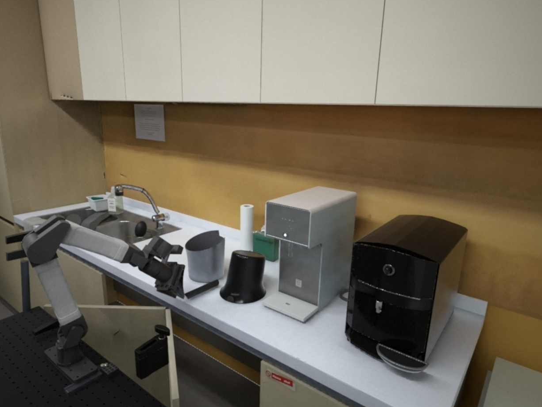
Give the 3D distance separating the grey water dispenser @ [321, 249] and the door @ [225, 44]. 2.7ft
I'm trying to tell which is farther from the camera, the black coffee machine @ [412, 321] or the door @ [225, 44]. the door
How far off is the grey water dispenser @ [321, 249] from whoever took this picture? 4.0ft
Not the pixel distance, the real one: how far is the spot at pixel [31, 181] from the black coffee machine @ [412, 321]? 7.7ft
Is the spot at pixel [201, 385] less than 3.4ft out from the lens? Yes or no? no
